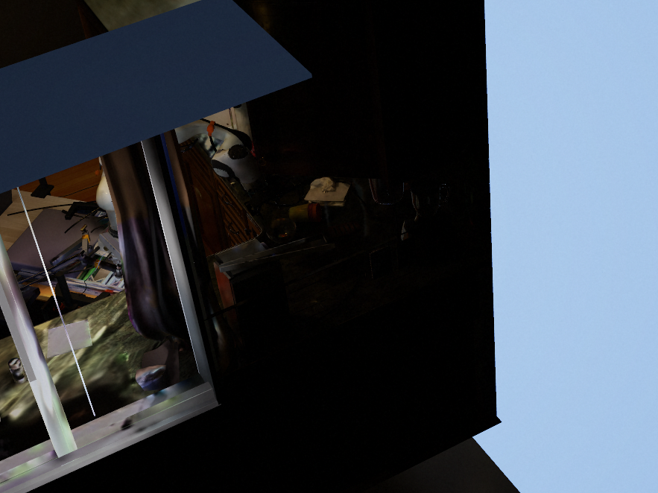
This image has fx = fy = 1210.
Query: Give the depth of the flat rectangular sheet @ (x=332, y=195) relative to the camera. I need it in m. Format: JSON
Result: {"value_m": 4.96}
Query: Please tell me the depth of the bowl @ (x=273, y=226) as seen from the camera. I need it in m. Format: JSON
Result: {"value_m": 4.79}
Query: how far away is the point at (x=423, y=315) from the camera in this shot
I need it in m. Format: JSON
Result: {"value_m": 4.59}
